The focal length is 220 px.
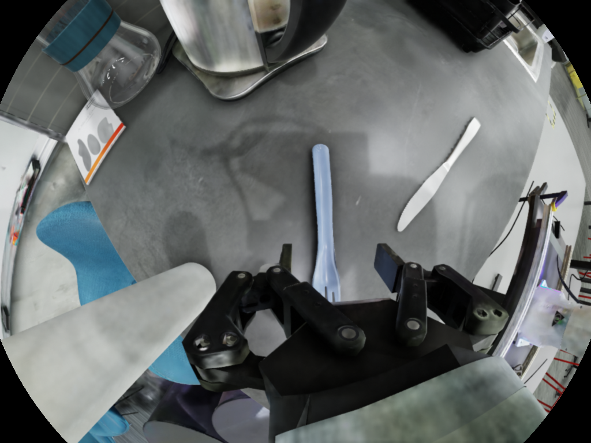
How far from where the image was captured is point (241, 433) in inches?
25.46

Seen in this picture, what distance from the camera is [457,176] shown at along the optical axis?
8.54 inches

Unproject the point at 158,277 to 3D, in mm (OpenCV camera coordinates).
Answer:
(-106, 44, 143)

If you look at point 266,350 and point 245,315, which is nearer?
point 245,315

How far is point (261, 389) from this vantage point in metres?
0.06

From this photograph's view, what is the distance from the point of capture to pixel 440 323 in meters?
0.07

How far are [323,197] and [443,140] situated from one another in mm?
176

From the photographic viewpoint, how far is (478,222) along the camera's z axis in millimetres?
217

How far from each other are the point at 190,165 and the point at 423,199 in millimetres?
259

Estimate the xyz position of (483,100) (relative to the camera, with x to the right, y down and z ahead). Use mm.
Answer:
(300, -193, 219)

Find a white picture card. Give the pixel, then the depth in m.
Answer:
(92, 137), 0.209 m

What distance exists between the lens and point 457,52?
220mm

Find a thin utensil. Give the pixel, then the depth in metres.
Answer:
[436,177], 0.213 metres

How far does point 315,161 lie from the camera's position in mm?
211

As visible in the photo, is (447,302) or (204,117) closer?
(447,302)

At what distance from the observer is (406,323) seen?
0.07 meters

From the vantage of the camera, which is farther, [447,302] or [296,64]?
[296,64]

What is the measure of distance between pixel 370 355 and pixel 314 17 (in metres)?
0.17

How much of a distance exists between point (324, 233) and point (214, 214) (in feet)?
0.37

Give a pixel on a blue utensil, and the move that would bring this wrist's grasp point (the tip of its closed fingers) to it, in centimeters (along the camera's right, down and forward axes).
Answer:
[329,273], offset (0.5, 2.8, 4.4)
